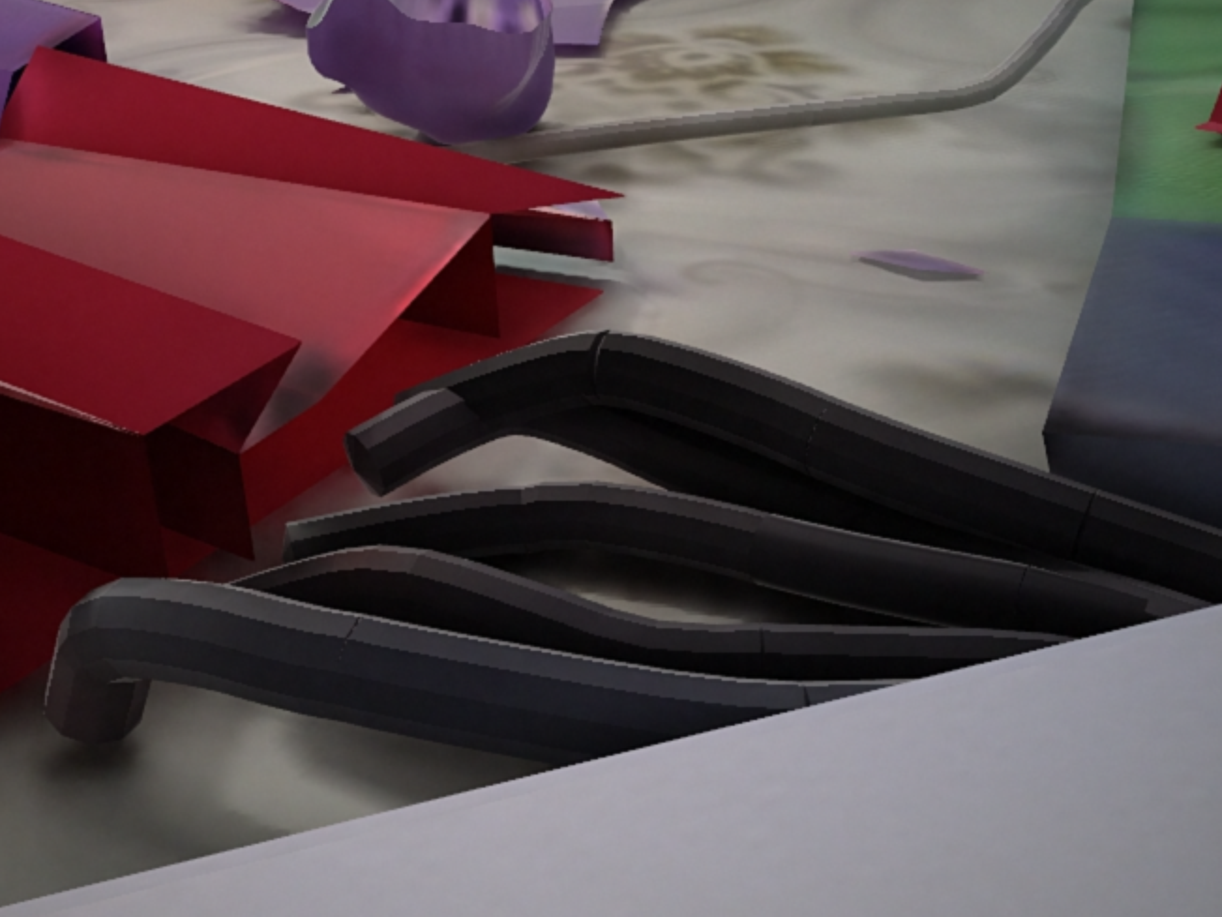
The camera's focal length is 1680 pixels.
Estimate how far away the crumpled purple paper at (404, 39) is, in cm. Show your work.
Physical size ≈ 5.5 cm
Edges: (307, 23), (554, 66)
Size in the image = √((554 − 307)² + (66 − 23)²) = 251 px
Distance from the camera = focal length × physical size / size in the image = 1680 × 5.5 / 251 = 36.8 cm
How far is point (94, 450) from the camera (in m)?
0.197
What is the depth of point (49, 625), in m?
0.198
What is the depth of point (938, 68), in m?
0.407
